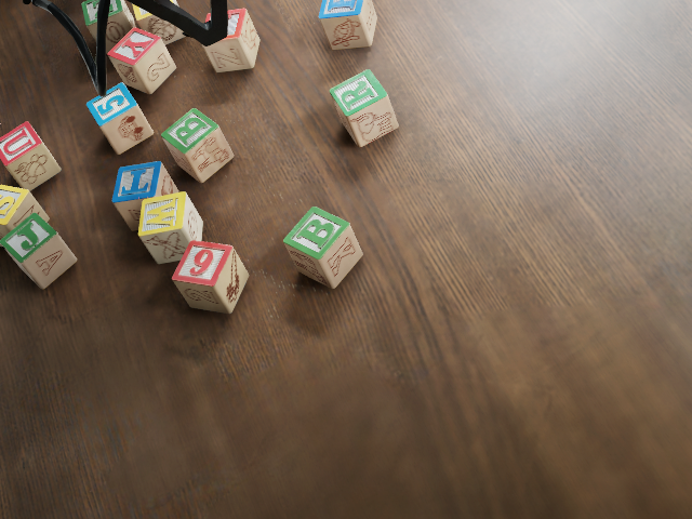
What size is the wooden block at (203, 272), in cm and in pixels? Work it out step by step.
True span ≈ 4.2 cm
Endpoints: (180, 261), (241, 291)
Span in the image = √((241 − 180)² + (291 − 261)²) = 68 px
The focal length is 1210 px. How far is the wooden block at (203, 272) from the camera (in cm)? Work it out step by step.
Depth = focal length × true span ÷ span in the image = 1210 × 4.2 ÷ 68 = 74.7 cm
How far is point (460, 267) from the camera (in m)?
0.697
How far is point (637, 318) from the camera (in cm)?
64.4
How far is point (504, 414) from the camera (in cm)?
63.2
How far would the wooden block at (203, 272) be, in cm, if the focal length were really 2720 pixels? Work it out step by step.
Depth = focal length × true span ÷ span in the image = 2720 × 4.2 ÷ 68 = 168.0 cm
